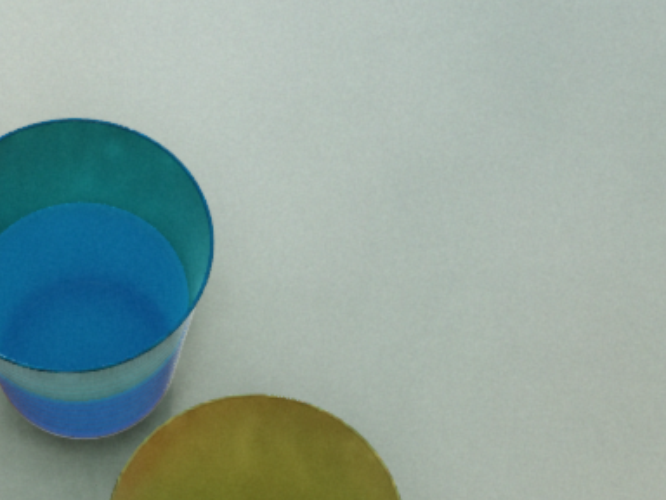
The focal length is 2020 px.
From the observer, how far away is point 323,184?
0.648 meters

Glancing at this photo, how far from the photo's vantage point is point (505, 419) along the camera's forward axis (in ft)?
2.022

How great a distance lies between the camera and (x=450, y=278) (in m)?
0.636

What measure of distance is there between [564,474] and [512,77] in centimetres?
14.0

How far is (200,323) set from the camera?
0.624 m

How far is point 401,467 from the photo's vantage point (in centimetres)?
60.7

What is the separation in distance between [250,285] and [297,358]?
0.094 feet

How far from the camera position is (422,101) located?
664 millimetres

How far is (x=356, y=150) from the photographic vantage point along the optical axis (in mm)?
655

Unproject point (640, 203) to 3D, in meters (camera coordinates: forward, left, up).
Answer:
(0.652, -0.099, 0.015)

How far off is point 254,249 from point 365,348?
4.8cm

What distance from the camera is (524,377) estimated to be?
623mm

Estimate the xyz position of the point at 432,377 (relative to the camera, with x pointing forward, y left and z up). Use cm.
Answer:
(62.1, -3.1, -3.9)

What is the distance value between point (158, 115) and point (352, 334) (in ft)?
0.324
